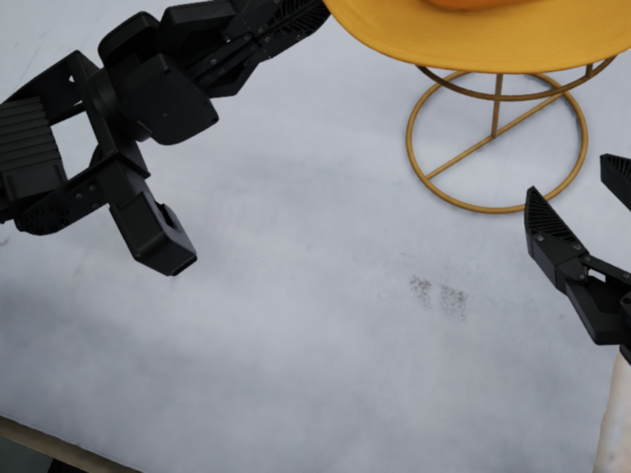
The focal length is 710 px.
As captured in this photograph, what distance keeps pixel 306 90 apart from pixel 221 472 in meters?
0.371

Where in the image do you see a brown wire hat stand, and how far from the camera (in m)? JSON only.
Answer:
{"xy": [461, 204], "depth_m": 0.622}

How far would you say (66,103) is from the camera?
1.747ft

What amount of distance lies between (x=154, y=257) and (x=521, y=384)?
0.999ft

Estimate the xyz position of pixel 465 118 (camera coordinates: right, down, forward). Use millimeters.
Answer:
(140, -110, 664)

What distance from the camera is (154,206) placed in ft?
1.451

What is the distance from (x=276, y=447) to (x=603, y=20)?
0.388 metres

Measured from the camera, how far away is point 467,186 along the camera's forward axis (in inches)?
24.96

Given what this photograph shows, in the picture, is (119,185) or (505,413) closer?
(119,185)

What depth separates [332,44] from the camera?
2.394ft

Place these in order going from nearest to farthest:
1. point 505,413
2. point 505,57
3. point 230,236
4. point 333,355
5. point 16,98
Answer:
point 505,57, point 16,98, point 505,413, point 333,355, point 230,236

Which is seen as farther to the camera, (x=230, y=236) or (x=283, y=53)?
(x=283, y=53)

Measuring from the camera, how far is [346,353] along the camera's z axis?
59.0 cm

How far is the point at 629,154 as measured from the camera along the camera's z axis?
620 millimetres

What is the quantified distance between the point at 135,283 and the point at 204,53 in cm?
26.3

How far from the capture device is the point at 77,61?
0.493m

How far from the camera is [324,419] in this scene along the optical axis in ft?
1.871

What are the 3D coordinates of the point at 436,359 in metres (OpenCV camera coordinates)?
(0.098, 0.100, 0.574)
